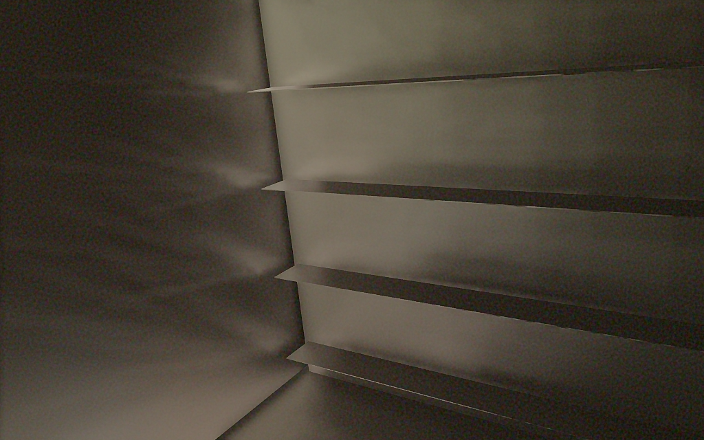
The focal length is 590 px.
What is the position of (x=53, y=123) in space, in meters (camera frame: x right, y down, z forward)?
(-0.223, -0.072, 0.436)

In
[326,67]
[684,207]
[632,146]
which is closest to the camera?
[684,207]

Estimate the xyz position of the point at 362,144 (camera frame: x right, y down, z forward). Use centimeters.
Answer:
(1.1, -7.5, 58.2)

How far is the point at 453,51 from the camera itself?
503 millimetres

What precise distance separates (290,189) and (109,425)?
0.270 m

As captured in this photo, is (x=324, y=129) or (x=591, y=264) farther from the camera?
(x=324, y=129)

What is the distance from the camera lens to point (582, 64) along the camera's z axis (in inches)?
17.72

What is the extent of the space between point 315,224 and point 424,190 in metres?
0.154

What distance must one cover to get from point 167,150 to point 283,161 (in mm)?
150

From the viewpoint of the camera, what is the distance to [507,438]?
56.9cm

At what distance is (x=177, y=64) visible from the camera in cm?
52.6

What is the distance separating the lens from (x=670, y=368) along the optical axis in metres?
0.481

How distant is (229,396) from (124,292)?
0.601ft

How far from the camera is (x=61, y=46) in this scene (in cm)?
43.7

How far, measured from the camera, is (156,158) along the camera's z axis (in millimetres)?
516

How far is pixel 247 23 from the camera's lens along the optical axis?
1.953 ft

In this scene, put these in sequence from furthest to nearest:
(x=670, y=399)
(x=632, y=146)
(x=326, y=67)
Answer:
1. (x=326, y=67)
2. (x=670, y=399)
3. (x=632, y=146)

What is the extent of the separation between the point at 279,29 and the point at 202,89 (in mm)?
107

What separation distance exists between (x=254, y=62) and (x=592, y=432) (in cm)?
47.4

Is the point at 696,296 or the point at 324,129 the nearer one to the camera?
the point at 696,296

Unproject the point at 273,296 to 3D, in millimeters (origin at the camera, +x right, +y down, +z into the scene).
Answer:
(-88, 87, 664)

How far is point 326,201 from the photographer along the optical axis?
2.062 feet

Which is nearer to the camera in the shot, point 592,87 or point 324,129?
point 592,87
